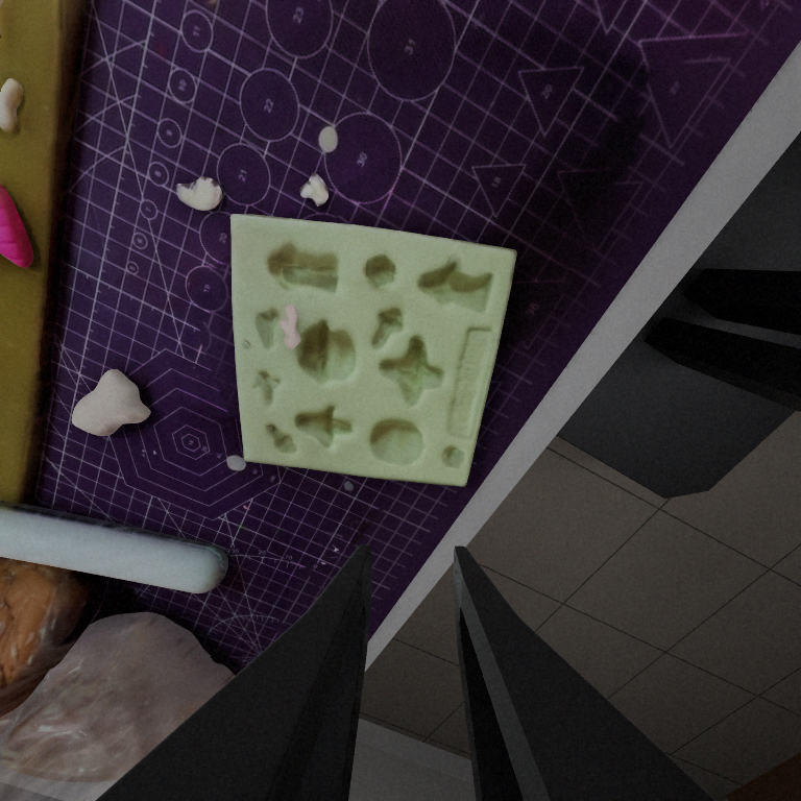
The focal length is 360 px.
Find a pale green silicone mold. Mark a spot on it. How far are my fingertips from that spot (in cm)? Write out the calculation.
Where the fingertips would meet: pixel (412, 563), depth ≈ 10.3 cm
Pale green silicone mold: pixel (345, 391), depth ≈ 16.3 cm
Ahead = object depth − fingertip depth = 16.3 − 10.3 = 6.0 cm
Right of the fingertips ≈ -2.8 cm
Down from the fingertips ≈ -5.0 cm
Distance = √(ahead² + right² + down²) = √(6.0² + (-2.8)² + (-5.0)²) = 8.3 cm
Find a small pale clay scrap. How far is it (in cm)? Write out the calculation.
Position in the image: (195, 195)
Edge pixels: (180, 200), (221, 188)
Span in the image = √((221 − 180)² + (200 − 188)²) = 43 px
True span ≈ 1.8 cm
Distance = focal length × true span ÷ span in the image = 360 × 1.8 ÷ 43 = 15.1 cm
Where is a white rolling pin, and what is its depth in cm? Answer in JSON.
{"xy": [62, 531], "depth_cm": 19.4}
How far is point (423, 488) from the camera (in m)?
0.198
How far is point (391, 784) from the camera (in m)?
1.374
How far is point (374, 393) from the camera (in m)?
0.163
